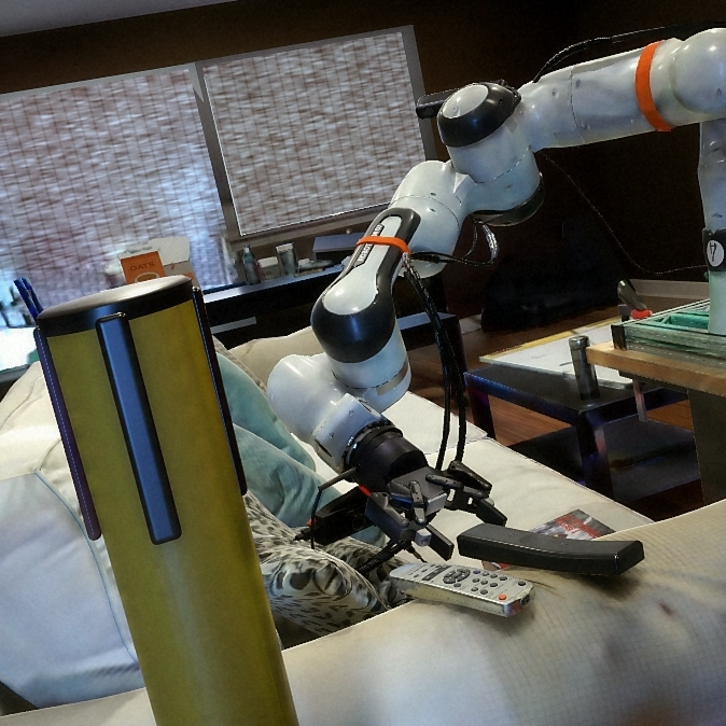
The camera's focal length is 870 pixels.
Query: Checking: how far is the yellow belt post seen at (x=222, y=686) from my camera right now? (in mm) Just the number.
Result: 382
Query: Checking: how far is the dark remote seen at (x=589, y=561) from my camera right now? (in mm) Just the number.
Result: 779
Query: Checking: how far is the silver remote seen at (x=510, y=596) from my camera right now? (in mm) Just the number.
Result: 756
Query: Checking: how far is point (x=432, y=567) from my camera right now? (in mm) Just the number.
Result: 849
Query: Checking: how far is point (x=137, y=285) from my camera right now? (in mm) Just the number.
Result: 381
